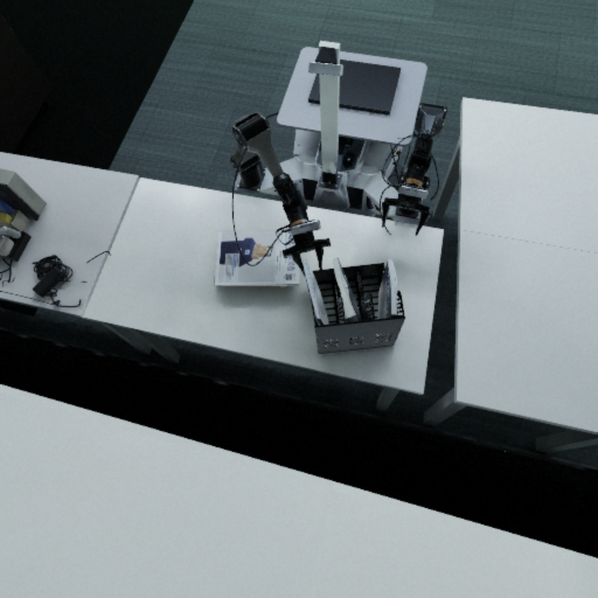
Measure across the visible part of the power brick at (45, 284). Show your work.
Actual span ≈ 10.9 cm
Edge pixels: (37, 293), (60, 270)
Span in pixels = √((60 − 37)² + (293 − 270)²) = 33 px
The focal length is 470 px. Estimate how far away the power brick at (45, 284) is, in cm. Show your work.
Distance from the camera = focal length × actual span / span in pixels = 470 × 10.9 / 33 = 155.2 cm
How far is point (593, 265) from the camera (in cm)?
156.5
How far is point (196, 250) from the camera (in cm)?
168.8
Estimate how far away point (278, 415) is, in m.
2.187
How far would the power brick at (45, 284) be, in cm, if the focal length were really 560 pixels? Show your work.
Distance from the camera = focal length × actual span / span in pixels = 560 × 10.9 / 33 = 185.0 cm
